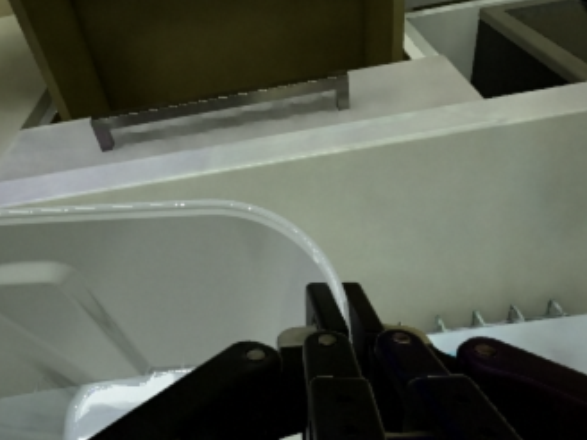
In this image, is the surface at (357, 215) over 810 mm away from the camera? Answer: no
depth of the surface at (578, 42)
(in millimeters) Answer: 575 mm
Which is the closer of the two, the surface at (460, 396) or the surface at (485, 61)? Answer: the surface at (460, 396)
